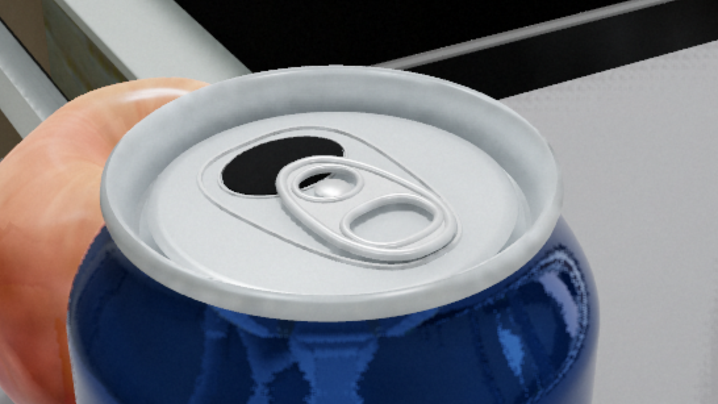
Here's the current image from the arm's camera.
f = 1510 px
Q: How far off is point <107, 65> from whoever took this picture?
[A] 632mm
[B] 1350mm
[C] 2882mm
[D] 296mm
A: B
Q: How far from point <212, 283> is point <697, 316>?
[A] 416mm
[B] 772mm
[C] 224mm
A: C
Q: Check: point <395, 290> nearer than 63mm to camera?
[A] No
[B] Yes
A: A
Q: What distance is point <363, 358> from the camera at?
[A] 160mm
[B] 234mm
A: A
Q: Estimate depth: point <589, 95>.
[A] 457mm
[B] 235mm
[C] 121mm
[D] 888mm
A: A
Q: Which one's nearer, point <697, 316> or point <212, 283>?
[A] point <212, 283>
[B] point <697, 316>
A: A
Q: distance camera point <32, 192>
[A] 457mm
[B] 284mm
A: B
